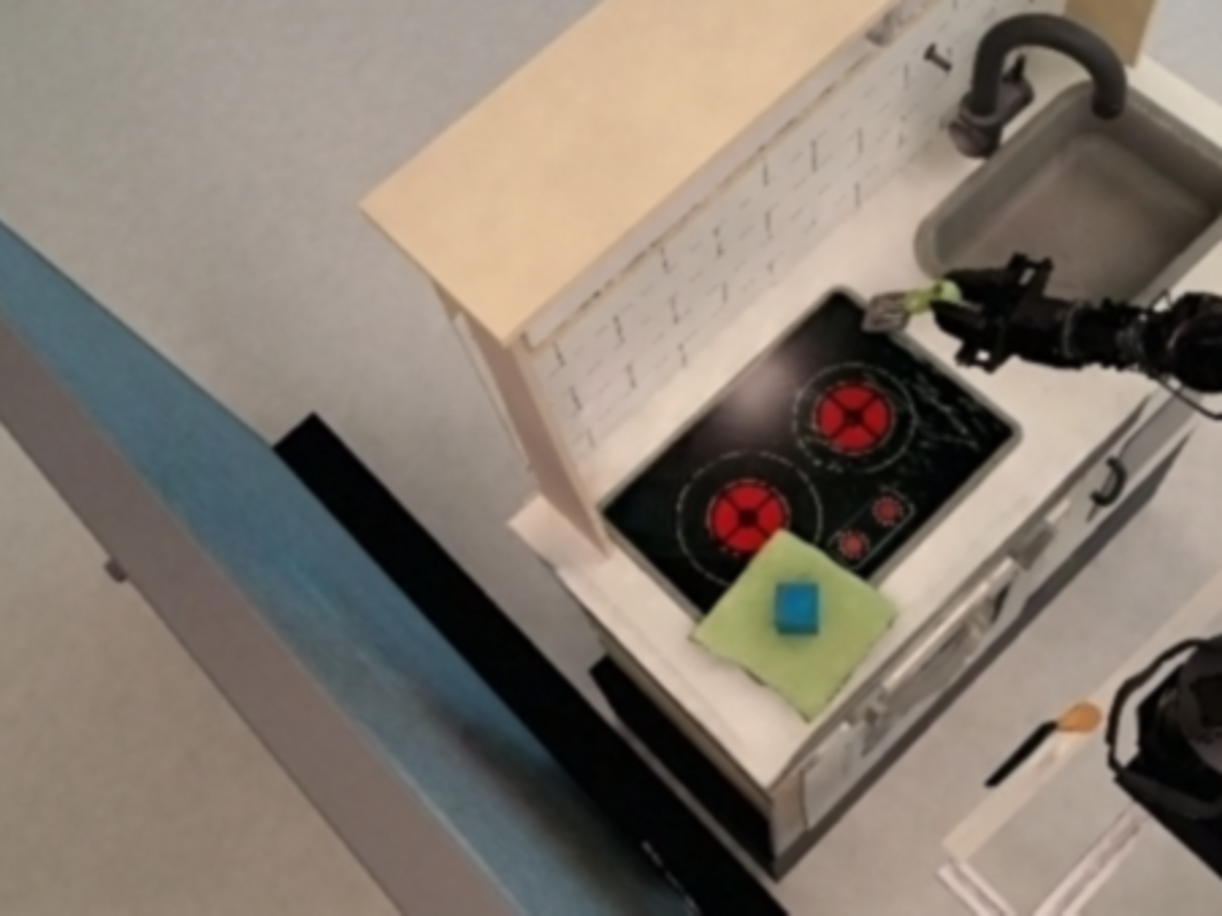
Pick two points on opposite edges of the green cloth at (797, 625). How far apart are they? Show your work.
Physical size ≈ 10.8 cm
Endpoints: (737, 578), (854, 671)
Size in pixels = √((854 − 737)² + (671 − 578)²) = 149 px
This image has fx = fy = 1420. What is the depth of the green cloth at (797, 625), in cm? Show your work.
Distance = focal length × physical size ÷ size in pixels = 1420 × 10.8 ÷ 149 = 102.9 cm
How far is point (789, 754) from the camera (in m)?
1.000
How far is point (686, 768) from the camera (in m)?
1.465
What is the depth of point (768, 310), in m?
1.142
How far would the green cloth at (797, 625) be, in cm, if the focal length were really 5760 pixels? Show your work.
Distance = focal length × physical size ÷ size in pixels = 5760 × 10.8 ÷ 149 = 417.5 cm
